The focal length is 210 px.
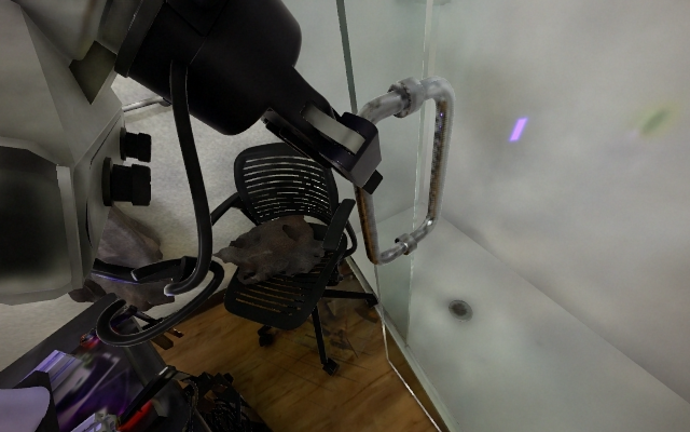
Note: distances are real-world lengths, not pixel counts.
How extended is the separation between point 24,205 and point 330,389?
119.6 cm

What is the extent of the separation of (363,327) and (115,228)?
44.61 inches

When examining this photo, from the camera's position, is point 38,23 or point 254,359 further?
point 254,359

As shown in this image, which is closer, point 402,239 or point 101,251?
point 402,239

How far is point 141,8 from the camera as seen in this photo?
0.225 ft

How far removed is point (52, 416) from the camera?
14.08 inches

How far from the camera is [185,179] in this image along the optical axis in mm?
909

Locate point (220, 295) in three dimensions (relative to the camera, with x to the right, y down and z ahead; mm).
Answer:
(-777, 495, 1338)

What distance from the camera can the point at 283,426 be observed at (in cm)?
89.7

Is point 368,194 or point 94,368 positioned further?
point 94,368

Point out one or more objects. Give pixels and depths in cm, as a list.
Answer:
- grey-brown towel (264, 246): 87.1 cm
- grey towel (294, 264): 89.2 cm
- black chair (328, 275): 81.4 cm

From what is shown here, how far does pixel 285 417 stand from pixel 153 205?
106.1cm

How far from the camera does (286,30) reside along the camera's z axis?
97 millimetres

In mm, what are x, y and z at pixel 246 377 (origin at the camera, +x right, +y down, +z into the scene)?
(-483, 789, 1050)

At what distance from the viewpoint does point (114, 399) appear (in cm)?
40.3

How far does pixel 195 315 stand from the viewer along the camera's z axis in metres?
1.344

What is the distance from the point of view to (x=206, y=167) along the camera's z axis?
91.7cm

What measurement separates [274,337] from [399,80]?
132.1cm
